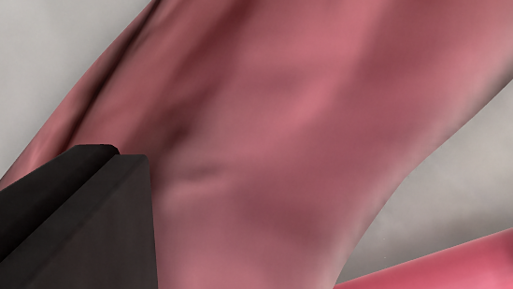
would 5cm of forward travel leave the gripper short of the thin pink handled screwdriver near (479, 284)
No.

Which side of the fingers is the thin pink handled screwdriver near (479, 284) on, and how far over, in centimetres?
1.4cm right.

